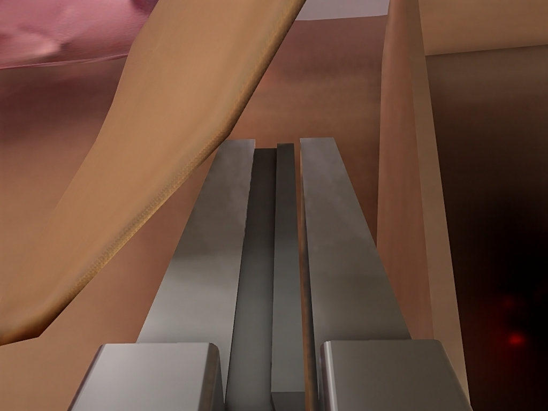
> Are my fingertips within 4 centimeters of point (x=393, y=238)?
Nope
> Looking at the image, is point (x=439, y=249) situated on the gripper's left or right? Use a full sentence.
Aligning the TCP with point (x=439, y=249) requires a shift to the right.
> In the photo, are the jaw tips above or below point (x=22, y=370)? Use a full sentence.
The jaw tips appear above point (x=22, y=370) in the photo.
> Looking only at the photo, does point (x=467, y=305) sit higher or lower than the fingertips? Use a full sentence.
In the photo, point (x=467, y=305) appears lower than the fingertips.
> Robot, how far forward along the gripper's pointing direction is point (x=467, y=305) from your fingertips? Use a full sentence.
Along the tool axis, point (x=467, y=305) sits beyond the tool tip by 94 millimeters.
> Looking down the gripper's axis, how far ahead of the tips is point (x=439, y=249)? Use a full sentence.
Projected onto the approach axis, the distance from the fingertips to point (x=439, y=249) comes to 17 millimeters.
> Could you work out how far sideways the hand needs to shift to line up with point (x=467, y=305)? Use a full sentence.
With respect to the gripper tips, the lateral displacement of point (x=467, y=305) is 62 millimeters to the right.
